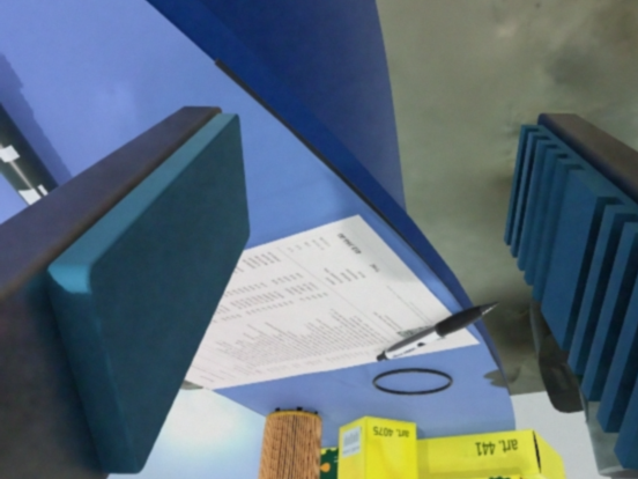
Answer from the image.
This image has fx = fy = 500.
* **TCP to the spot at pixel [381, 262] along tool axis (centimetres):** 17.9
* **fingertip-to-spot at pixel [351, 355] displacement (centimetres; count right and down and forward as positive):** -1.6, 26.1, 25.8
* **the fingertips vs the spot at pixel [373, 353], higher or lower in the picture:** higher
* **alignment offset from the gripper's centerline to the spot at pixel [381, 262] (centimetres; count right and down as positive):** 0.6, 12.2
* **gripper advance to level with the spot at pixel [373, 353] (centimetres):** 25.5
